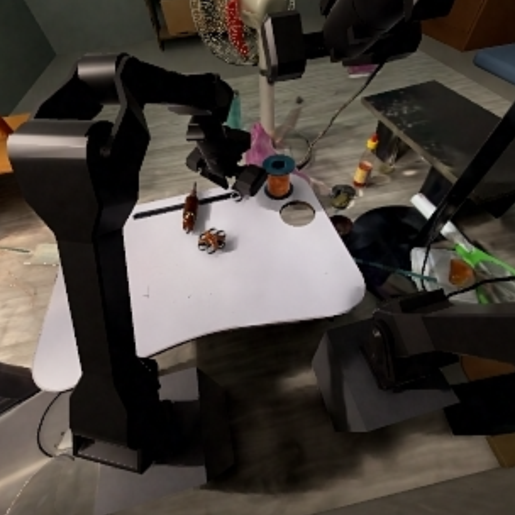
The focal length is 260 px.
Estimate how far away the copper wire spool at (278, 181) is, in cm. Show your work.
Physical size ≈ 10.6 cm
Opposite edges: (278, 154), (278, 199)
Size in the image = 199 − 154 = 45 px
Distance = focal length × physical size ÷ size in the image = 260 × 10.6 ÷ 45 = 61.2 cm
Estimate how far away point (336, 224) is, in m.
0.780
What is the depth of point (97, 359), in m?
0.241
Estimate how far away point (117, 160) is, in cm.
19.0
